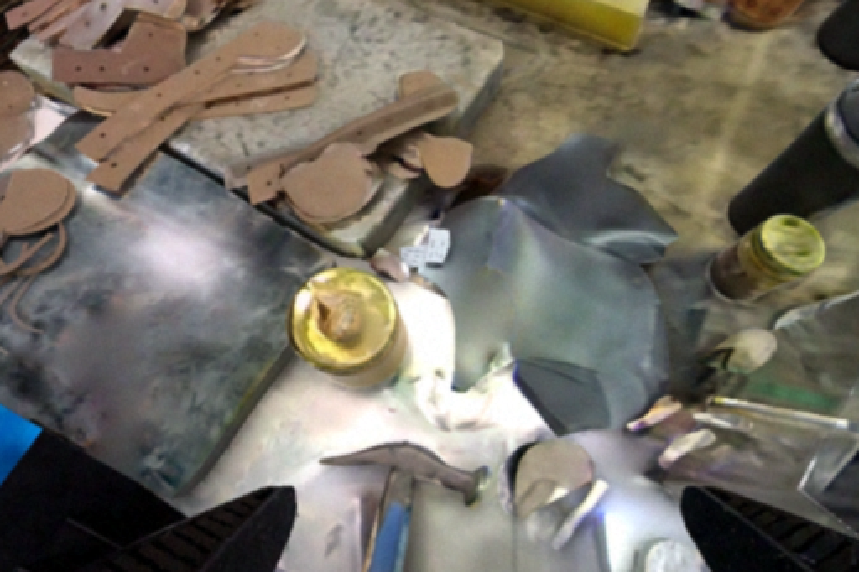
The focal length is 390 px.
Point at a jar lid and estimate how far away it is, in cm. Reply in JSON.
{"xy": [334, 307], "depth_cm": 28.8}
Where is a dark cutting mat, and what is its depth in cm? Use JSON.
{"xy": [173, 324], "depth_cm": 34.3}
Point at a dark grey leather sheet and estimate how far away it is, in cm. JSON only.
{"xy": [576, 234], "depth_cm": 39.2}
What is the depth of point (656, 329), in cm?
37.8
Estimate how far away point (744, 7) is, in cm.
53.4
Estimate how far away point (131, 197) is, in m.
0.375
